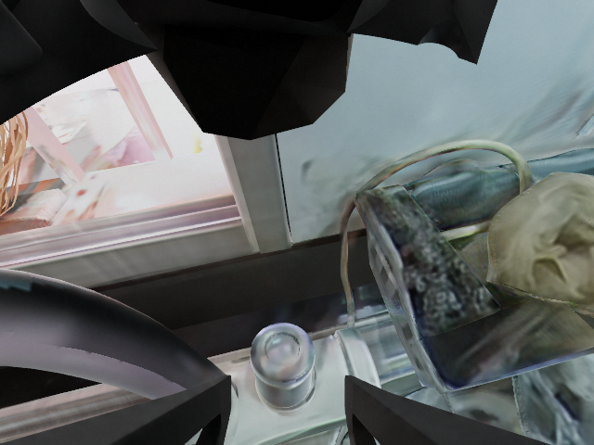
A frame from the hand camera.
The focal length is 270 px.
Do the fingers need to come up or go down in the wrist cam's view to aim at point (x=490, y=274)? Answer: up
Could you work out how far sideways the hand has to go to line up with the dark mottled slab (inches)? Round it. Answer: 4 inches to the right
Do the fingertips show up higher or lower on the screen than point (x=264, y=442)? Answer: higher
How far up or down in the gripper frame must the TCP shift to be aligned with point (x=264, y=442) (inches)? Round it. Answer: 3 inches down
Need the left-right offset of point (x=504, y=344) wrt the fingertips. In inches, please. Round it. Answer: 5 inches to the right
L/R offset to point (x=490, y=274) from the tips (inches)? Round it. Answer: 5 inches to the right
